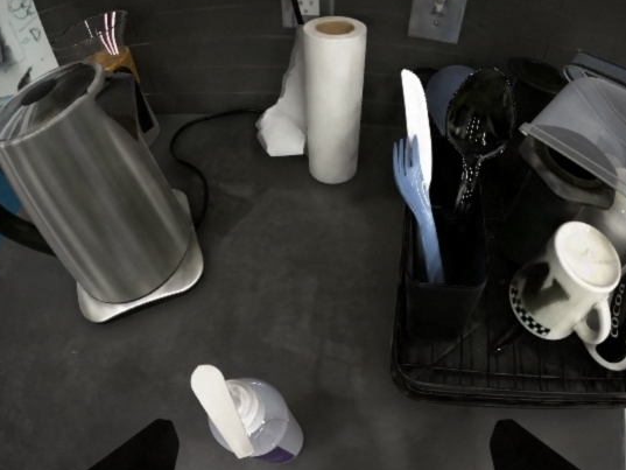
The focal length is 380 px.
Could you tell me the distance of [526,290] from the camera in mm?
306

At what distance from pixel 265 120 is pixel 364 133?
0.167 meters

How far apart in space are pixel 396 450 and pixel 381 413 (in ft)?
0.127

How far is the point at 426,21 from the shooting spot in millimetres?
411

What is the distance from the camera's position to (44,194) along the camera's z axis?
254 mm

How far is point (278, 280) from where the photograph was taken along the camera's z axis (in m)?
0.413

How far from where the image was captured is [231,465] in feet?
0.976

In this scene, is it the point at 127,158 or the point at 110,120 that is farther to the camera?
the point at 127,158

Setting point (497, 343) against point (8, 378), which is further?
point (8, 378)

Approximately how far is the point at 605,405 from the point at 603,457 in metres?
0.076

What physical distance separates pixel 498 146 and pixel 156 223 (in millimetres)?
317

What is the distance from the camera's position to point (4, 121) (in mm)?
233

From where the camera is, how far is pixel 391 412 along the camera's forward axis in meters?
0.323

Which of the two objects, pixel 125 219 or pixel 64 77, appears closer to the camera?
pixel 64 77

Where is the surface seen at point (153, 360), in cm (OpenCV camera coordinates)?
(-16.9, 13.0, 36.0)

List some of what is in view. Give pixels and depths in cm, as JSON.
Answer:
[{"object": "white paper towel roll", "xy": [310, 110], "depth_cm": 41.7}, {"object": "black dish rack", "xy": [533, 394], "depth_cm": 21.1}, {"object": "silver electric kettle", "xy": [105, 186], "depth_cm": 28.3}, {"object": "smaller white mug", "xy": [558, 309], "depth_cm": 27.5}]

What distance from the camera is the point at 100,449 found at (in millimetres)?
301

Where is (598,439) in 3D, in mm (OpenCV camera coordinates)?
(297, 212, 277)
